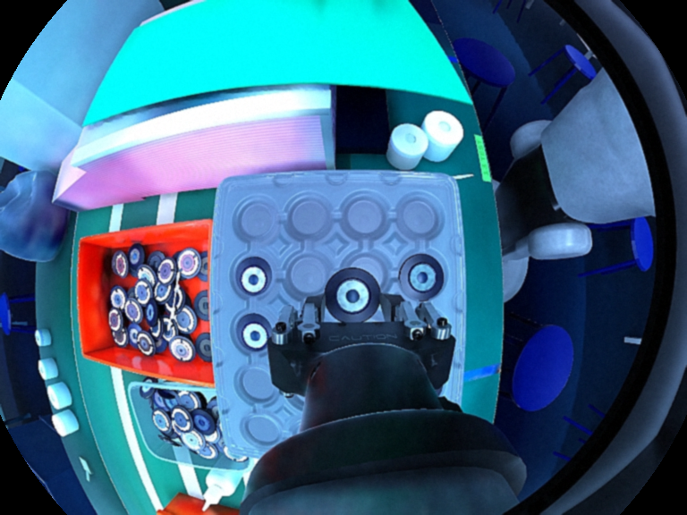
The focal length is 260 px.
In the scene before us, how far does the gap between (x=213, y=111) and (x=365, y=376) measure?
0.26 meters

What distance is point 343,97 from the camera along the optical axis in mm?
396

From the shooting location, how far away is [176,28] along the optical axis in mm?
212

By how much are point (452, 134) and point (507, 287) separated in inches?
30.91

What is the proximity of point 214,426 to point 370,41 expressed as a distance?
548mm

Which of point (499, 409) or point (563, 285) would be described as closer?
point (499, 409)

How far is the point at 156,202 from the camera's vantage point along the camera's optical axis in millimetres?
401

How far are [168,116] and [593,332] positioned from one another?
7.057 ft

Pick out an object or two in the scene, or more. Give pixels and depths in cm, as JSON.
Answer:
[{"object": "white jar", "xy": [403, 162], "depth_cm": 37.6}, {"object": "glue bottle", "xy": [216, 489], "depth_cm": 25.6}, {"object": "blue stool", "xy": [546, 344], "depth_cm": 66.1}]

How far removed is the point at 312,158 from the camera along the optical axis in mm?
305

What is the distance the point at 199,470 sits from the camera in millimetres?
343

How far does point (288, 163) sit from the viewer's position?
31.4 cm

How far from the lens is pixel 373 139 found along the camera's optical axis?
0.39 meters

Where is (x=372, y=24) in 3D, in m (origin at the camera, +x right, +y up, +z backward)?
(0.032, 0.257, -0.205)

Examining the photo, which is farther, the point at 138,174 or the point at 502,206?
the point at 502,206

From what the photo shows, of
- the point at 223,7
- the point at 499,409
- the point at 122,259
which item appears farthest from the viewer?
the point at 499,409

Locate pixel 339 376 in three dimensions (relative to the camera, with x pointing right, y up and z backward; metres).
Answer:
(-0.001, -0.036, -0.074)

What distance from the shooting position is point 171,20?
0.22m
